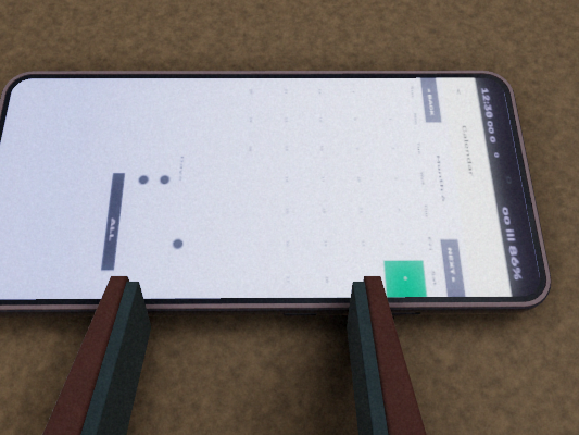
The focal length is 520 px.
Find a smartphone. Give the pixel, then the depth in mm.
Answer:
(79, 168), 157 mm

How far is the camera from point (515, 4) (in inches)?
7.77

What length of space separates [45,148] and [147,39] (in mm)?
57

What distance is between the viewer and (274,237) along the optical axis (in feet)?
0.49

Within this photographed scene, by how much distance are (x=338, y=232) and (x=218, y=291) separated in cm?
3.8

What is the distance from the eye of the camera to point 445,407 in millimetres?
145

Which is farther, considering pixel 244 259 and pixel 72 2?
pixel 72 2

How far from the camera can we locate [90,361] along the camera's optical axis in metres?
0.11

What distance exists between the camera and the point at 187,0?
19.6cm

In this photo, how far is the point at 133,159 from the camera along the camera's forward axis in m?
0.16

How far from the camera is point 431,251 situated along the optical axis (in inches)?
5.89

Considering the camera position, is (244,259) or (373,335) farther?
(244,259)

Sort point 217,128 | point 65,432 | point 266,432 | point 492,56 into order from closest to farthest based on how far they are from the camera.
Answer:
1. point 65,432
2. point 266,432
3. point 217,128
4. point 492,56

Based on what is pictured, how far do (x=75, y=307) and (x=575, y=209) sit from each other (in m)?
0.15

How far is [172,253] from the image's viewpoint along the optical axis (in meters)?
0.15

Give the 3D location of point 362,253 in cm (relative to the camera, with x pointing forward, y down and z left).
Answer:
(14.9, 1.0, -2.1)

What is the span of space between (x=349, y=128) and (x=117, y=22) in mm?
96

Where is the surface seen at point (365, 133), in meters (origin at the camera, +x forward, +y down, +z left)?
(0.163, -0.026, -0.024)
